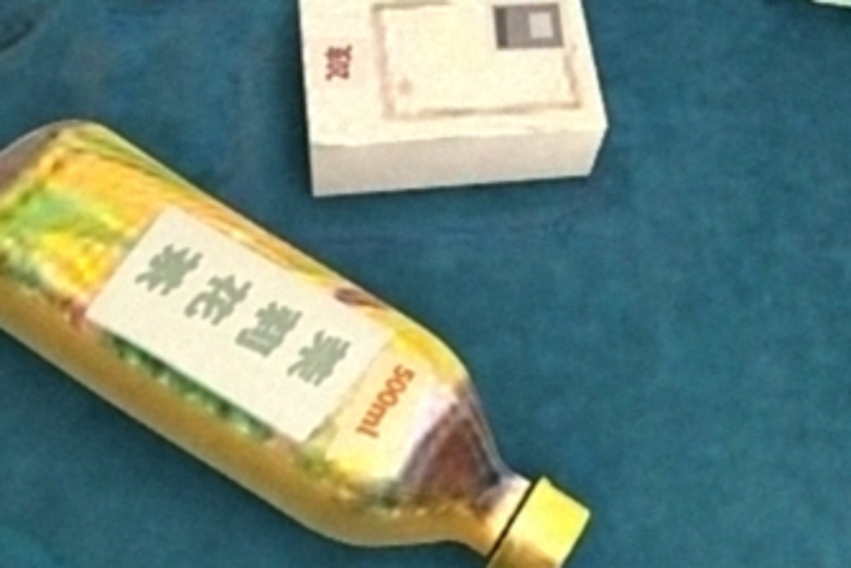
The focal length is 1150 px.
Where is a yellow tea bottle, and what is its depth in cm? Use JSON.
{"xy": [301, 362], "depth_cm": 32.8}
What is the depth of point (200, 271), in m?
0.34
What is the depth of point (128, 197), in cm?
34.6
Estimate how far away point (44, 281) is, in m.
0.33
